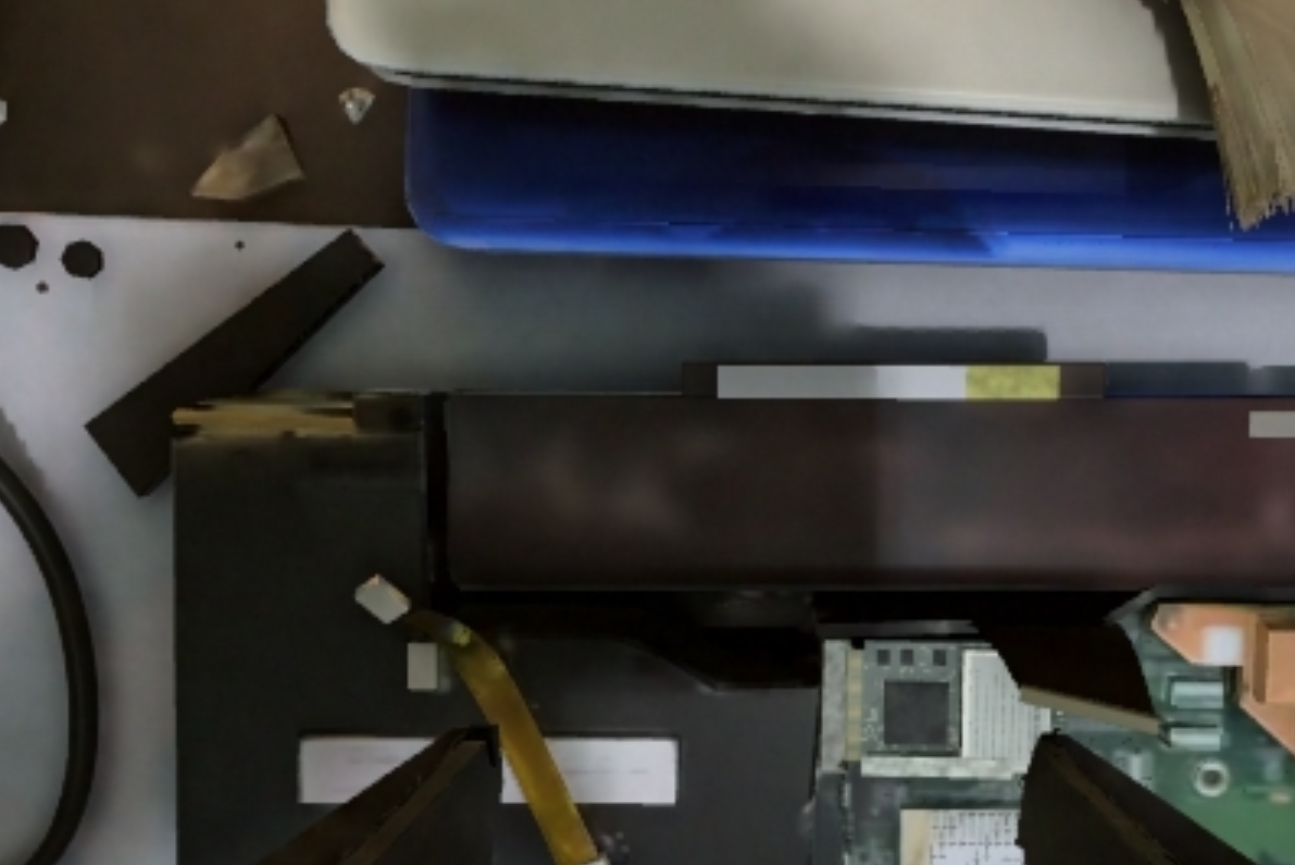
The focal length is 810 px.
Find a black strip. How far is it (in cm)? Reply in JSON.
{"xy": [275, 331], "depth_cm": 20.1}
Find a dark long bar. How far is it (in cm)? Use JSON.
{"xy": [1104, 468], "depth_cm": 17.8}
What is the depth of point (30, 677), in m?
0.21
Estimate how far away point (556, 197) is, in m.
0.17
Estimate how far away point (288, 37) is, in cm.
20.5
